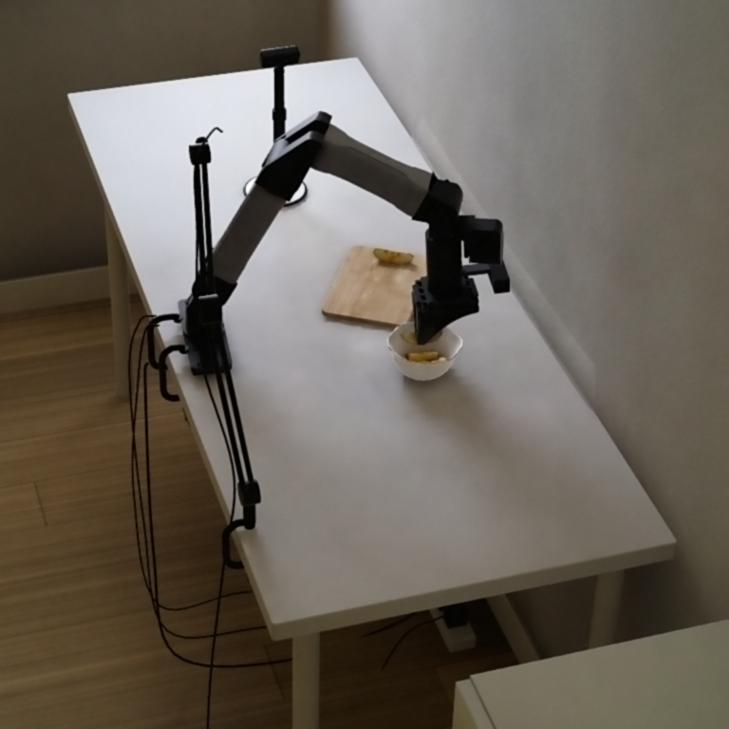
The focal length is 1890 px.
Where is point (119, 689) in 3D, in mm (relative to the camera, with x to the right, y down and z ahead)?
(-460, 610, 3537)

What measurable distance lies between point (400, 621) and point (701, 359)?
1.235 meters

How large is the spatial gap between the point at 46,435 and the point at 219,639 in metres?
0.745

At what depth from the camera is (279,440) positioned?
297.5cm

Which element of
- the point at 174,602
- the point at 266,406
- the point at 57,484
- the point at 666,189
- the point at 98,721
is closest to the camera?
the point at 666,189

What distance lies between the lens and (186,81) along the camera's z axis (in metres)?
3.919

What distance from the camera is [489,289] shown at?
10.925 ft

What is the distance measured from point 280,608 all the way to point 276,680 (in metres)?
0.929

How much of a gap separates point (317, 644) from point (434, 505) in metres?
0.277

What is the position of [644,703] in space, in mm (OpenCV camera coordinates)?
(354, 429, 2387)

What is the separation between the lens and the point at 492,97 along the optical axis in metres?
3.276

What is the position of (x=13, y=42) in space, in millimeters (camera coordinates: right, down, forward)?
(-765, -703, 4112)

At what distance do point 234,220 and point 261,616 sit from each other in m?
1.004

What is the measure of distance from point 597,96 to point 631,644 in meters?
0.852

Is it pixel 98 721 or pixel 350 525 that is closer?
pixel 350 525

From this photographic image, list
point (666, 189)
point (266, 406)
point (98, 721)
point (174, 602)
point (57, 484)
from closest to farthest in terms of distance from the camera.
point (666, 189)
point (266, 406)
point (98, 721)
point (174, 602)
point (57, 484)

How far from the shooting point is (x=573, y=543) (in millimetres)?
2798

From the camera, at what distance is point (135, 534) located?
3.884 meters

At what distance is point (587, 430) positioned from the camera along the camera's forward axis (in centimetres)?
301.4

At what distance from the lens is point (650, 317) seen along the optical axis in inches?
109.38

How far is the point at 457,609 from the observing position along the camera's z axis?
3632 millimetres

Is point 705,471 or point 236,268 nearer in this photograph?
point 705,471

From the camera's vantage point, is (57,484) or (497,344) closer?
(497,344)
